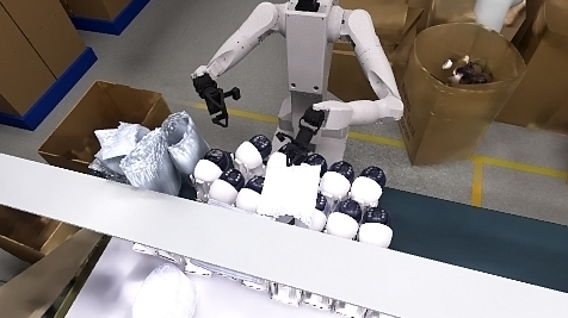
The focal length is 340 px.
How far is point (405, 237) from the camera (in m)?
1.349
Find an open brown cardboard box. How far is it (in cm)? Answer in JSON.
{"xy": [440, 107], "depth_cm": 199.5}
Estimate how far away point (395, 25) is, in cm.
231.3
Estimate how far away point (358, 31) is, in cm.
152.3
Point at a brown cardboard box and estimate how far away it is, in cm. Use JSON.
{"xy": [551, 32], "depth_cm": 204.3}
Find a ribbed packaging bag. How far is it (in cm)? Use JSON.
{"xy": [278, 182], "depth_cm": 126.5}
